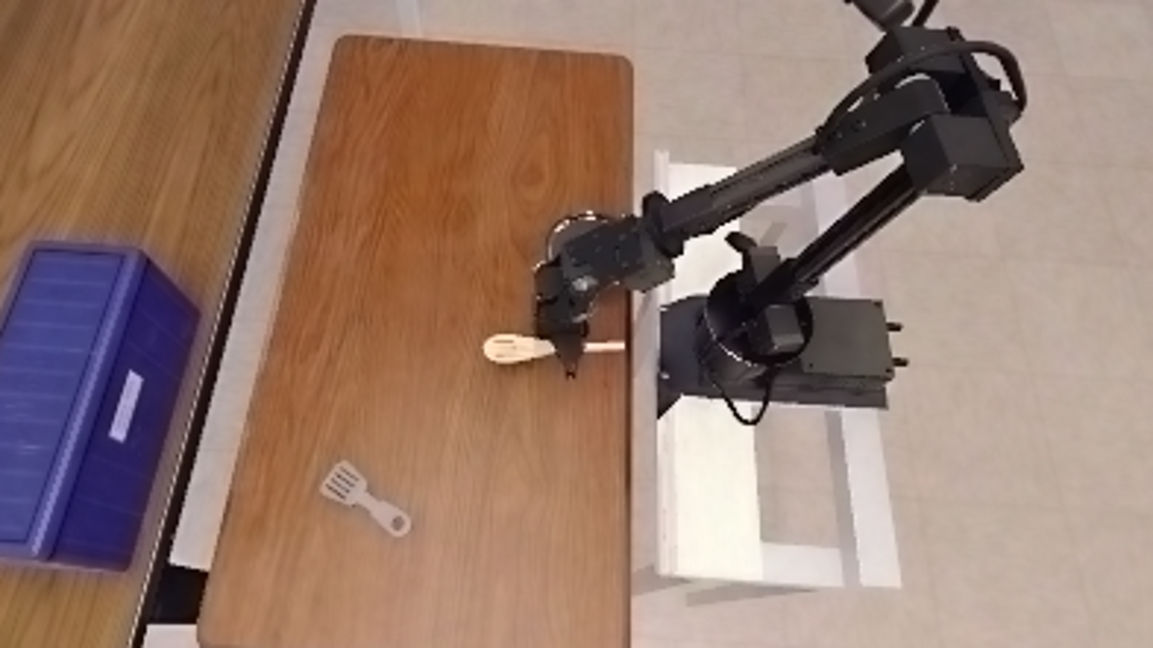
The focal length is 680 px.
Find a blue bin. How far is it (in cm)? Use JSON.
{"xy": [36, 455], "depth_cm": 46.1}
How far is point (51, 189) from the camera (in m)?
0.684
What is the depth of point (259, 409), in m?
0.698
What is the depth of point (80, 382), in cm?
48.2
